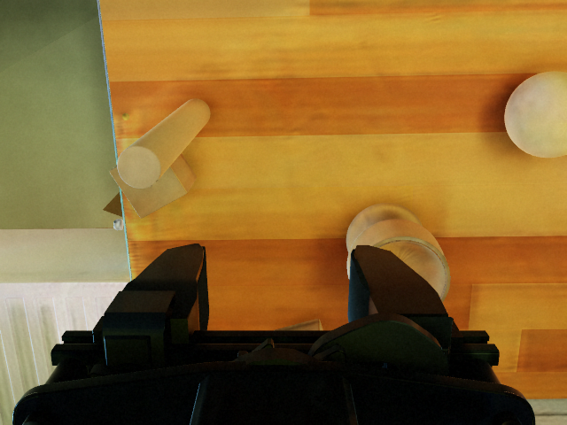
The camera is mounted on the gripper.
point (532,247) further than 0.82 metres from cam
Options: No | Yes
No
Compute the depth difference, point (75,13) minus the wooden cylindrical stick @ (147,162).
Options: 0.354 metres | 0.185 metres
0.185 metres
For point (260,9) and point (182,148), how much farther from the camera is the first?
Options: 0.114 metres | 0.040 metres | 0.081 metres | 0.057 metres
0.057 metres
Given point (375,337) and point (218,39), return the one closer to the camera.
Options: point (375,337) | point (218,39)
point (375,337)
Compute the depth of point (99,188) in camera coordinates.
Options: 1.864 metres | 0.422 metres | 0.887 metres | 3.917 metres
0.422 metres
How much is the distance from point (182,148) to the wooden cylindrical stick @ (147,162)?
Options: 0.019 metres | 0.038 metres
0.038 metres
